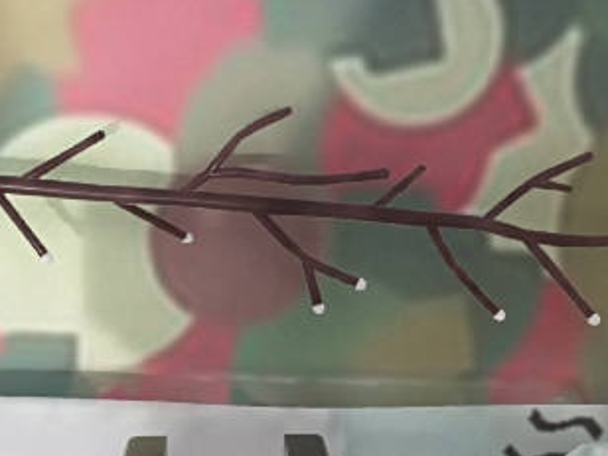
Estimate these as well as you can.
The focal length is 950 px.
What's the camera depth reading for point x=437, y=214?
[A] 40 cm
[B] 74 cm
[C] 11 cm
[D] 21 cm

D

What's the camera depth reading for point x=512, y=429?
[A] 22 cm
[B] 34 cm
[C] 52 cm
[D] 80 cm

A

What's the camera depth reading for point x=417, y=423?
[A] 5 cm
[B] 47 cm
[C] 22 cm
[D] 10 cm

C

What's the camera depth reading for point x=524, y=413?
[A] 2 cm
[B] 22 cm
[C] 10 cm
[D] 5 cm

B

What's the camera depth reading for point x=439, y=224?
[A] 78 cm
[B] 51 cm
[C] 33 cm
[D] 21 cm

D

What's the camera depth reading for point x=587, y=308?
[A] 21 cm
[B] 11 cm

A

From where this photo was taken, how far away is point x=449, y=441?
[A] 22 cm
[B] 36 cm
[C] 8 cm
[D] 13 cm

A

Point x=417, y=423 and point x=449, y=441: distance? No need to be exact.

1 cm

